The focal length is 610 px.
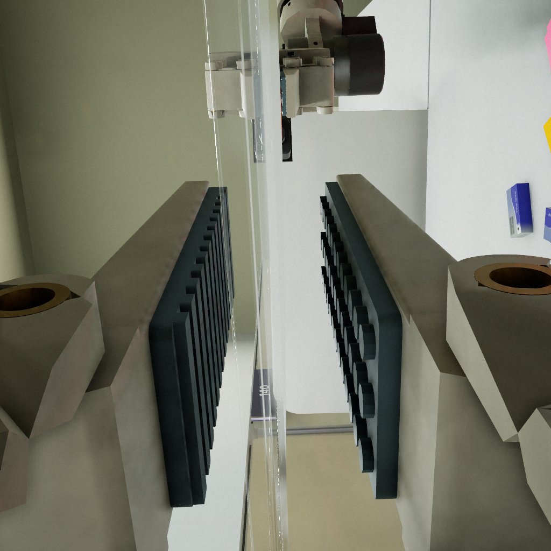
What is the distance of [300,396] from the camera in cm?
114.3

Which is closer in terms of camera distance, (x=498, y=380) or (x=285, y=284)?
(x=498, y=380)

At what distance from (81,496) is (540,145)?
628mm

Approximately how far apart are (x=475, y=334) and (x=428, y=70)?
106.1 cm

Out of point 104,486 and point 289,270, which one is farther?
point 289,270

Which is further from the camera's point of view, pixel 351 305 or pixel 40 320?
pixel 351 305

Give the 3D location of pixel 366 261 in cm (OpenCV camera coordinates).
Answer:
(0.9, -0.1, 6.4)

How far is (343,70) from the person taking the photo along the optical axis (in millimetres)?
580

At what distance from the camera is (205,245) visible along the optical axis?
0.071 metres

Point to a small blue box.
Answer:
(520, 206)

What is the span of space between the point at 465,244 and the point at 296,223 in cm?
31.3

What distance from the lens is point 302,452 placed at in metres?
1.104

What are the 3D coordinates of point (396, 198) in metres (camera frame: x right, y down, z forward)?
(0.206, -0.130, 1.044)

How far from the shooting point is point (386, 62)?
136.0 cm

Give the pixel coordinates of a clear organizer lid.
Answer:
[254, 307]

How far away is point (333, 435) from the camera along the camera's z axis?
1.157 m

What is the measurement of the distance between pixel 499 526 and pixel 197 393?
29 mm

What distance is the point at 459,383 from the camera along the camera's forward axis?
0.127 ft

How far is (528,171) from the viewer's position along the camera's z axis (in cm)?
62.2
